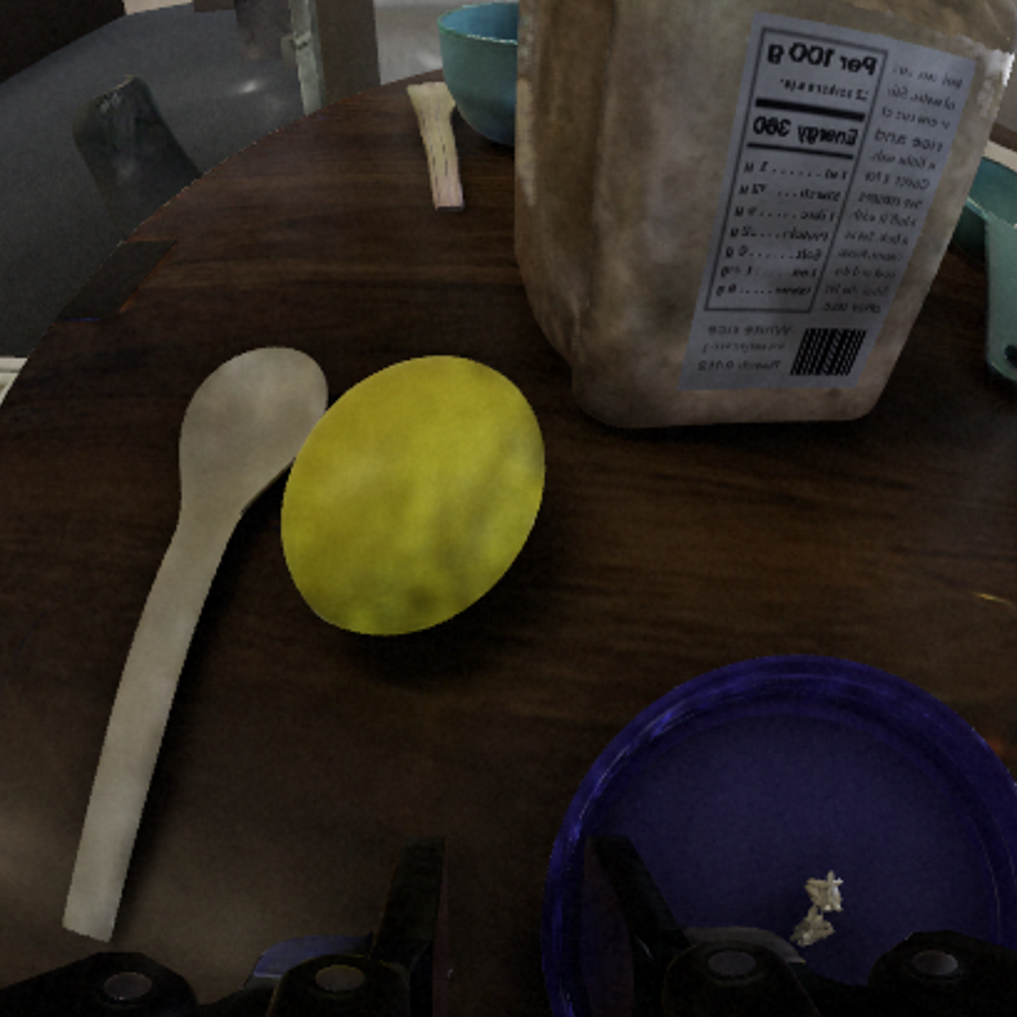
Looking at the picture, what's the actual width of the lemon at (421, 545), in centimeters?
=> About 5.4 centimeters across.
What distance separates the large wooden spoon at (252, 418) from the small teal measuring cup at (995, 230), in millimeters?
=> It's about 276 millimeters.
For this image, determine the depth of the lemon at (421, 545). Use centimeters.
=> 11.7 centimeters or so.
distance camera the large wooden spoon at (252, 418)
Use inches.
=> The large wooden spoon at (252, 418) sits about 7.2 inches away.
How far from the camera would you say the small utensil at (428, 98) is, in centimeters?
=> 30.2 centimeters from the camera.
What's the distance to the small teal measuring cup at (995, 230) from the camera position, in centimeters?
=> I'd say 21.7 centimeters.
